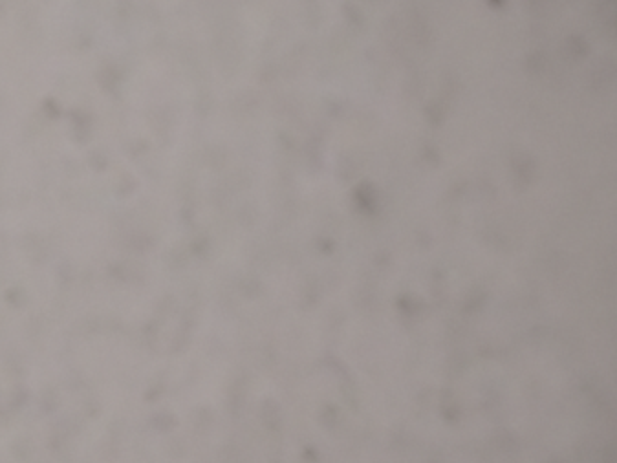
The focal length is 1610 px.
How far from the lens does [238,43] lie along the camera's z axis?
0.845 feet

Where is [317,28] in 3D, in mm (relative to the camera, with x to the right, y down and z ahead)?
(1, -32, 257)

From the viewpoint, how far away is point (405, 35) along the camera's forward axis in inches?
10.08

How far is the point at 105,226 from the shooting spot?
265 millimetres

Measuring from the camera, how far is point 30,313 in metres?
0.269

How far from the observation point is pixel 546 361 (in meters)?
0.266

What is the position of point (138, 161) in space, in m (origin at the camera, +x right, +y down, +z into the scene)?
(-0.028, -0.011, 0.262)

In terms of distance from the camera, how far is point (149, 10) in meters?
0.257

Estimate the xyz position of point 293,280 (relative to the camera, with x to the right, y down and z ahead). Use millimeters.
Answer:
(-2, 8, 265)

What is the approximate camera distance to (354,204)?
0.860 feet

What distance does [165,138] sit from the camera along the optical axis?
0.261 metres

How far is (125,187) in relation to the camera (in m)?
0.263

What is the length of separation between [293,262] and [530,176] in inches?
1.60
